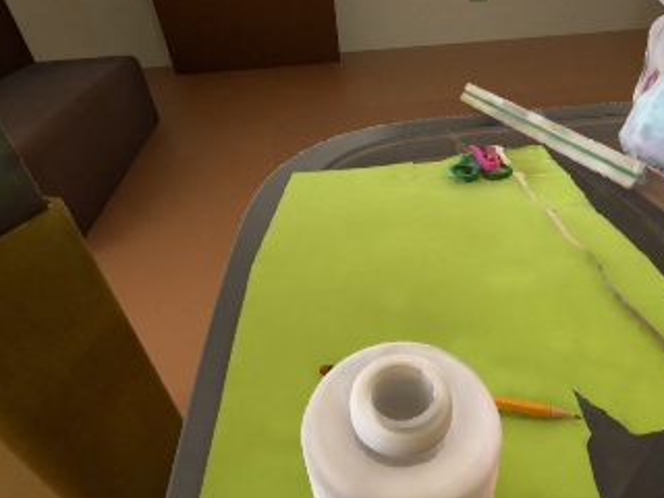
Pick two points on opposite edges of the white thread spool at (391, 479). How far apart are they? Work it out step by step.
Real size ≈ 4.3 cm
Edges: (309, 479), (495, 479)
Size in the image = 495 - 309 = 186 px
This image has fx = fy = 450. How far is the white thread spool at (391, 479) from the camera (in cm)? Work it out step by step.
Distance = focal length * real size / size in the image = 450 * 4.3 / 186 = 10.4 cm
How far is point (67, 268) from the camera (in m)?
0.42
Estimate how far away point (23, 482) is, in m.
0.45
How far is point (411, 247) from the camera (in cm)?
36.4
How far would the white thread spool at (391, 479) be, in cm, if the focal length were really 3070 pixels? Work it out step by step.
Distance = focal length * real size / size in the image = 3070 * 4.3 / 186 = 71.0 cm
